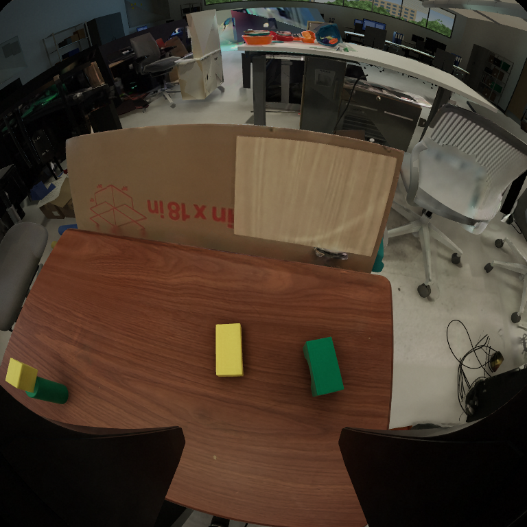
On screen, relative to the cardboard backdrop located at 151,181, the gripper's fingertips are lower.
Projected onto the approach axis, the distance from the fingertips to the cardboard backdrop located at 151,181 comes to 0.309 m.
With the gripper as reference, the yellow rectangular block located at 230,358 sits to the left.
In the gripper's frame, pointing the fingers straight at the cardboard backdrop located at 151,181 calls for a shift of 0.182 m left and 0.162 m up.
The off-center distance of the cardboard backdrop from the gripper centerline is 0.182 m left.
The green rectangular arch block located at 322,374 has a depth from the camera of 0.236 m.
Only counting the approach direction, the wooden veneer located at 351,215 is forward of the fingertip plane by 0.262 m.
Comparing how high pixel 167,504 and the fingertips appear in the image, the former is lower.
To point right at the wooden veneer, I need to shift 0.125 m right and 0.102 m up.
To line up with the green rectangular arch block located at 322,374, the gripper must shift right.
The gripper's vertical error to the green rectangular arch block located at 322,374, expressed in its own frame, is 0.058 m down.
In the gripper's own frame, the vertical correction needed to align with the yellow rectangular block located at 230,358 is 0.053 m down.
